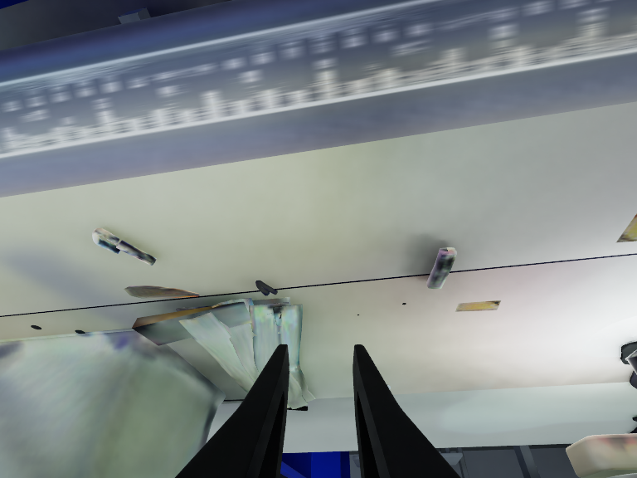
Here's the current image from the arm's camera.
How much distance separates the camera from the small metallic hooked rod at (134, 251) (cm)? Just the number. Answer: 14.1
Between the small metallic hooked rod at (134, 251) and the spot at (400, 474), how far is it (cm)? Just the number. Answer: 13.2
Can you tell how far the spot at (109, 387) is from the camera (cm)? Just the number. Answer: 18.5
